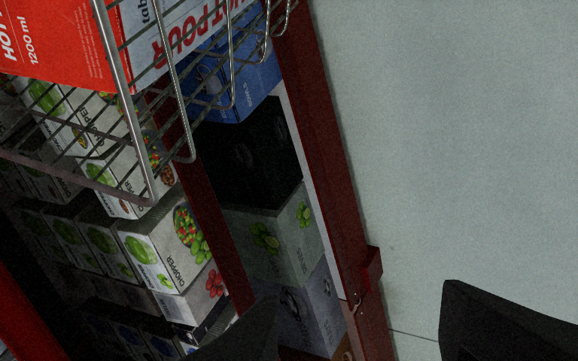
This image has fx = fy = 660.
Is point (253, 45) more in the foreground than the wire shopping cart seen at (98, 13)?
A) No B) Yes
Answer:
A
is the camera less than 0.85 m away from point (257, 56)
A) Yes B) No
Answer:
B
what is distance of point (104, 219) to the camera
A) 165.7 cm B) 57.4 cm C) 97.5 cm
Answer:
C
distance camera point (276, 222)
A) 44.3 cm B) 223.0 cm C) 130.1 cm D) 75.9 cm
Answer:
C
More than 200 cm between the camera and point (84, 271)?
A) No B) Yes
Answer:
A
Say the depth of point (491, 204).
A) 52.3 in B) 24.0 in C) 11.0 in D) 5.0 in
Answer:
A
